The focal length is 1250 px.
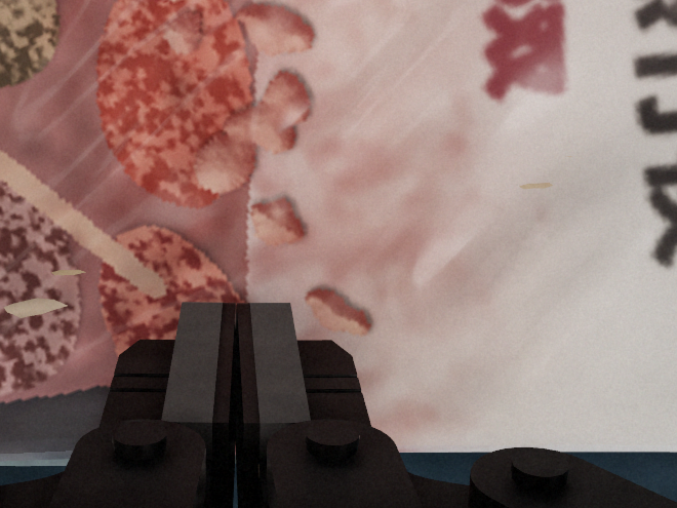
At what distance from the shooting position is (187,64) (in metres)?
0.164

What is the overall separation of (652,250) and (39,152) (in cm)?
8.1

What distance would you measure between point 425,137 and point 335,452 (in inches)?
2.39

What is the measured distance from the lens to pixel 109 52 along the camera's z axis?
165 mm

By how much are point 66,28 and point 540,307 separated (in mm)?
72

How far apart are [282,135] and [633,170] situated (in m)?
0.045

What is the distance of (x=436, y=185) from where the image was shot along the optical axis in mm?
162

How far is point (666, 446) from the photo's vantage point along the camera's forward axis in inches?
6.55

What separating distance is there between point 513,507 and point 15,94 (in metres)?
0.094

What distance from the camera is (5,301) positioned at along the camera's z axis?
168 millimetres

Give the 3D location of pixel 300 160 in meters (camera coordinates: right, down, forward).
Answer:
(-0.005, -0.012, 0.163)

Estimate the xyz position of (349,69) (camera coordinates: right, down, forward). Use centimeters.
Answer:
(0.1, -2.4, 16.3)

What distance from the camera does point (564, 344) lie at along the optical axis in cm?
16.1

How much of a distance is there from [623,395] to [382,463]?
0.059 metres

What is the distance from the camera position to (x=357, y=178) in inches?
6.44

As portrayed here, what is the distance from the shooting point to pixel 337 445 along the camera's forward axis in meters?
0.112

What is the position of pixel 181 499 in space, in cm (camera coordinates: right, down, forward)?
(-1.3, 2.1, 10.5)

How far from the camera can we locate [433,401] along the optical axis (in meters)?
0.165
